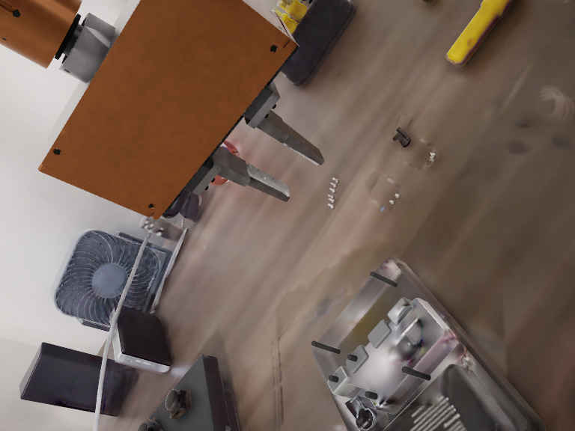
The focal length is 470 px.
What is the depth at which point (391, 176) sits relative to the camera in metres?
0.341

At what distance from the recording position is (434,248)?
285 millimetres

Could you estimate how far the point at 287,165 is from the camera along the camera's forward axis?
46.9 centimetres

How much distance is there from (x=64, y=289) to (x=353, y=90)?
38.2 centimetres

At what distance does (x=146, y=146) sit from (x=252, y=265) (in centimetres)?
18.7

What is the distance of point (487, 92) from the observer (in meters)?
0.300

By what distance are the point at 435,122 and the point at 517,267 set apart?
0.128 meters

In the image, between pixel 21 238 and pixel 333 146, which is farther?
pixel 21 238

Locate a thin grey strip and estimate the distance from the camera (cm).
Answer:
[180,246], 59.9 cm

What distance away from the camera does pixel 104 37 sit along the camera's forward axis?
258 mm

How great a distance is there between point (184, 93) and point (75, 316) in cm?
37.0

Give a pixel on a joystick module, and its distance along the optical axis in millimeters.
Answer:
(175, 402), 370 millimeters

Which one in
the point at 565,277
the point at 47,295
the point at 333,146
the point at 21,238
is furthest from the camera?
the point at 47,295

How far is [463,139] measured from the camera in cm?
30.1

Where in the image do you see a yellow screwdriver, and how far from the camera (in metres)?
[494,13], 0.308 metres

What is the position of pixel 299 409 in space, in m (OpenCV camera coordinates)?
(0.008, 0.134, 0.323)

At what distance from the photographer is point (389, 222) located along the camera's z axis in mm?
324

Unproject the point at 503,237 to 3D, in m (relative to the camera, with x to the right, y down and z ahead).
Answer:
(0.116, 0.012, 0.252)

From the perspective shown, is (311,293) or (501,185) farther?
(311,293)

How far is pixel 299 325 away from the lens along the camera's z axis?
358mm
